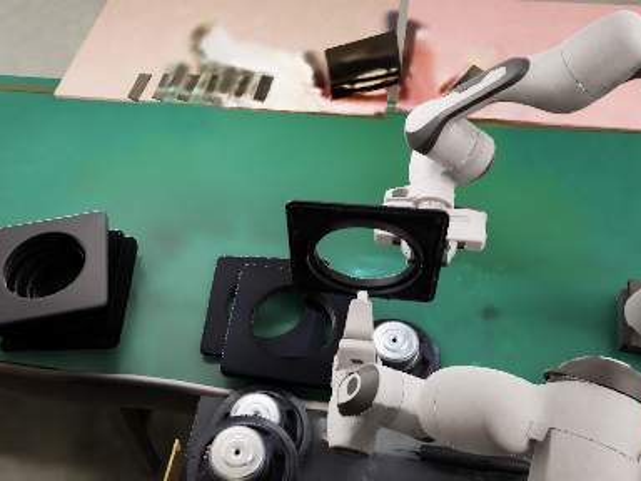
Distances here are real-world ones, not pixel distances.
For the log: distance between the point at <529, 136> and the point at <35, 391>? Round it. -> 5 ft.
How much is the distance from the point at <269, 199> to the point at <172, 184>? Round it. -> 1 ft.
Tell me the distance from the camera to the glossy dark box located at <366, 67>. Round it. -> 7 ft.
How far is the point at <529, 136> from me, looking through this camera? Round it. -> 7 ft.
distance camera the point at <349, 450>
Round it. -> 4 ft.
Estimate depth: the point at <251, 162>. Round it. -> 6 ft.
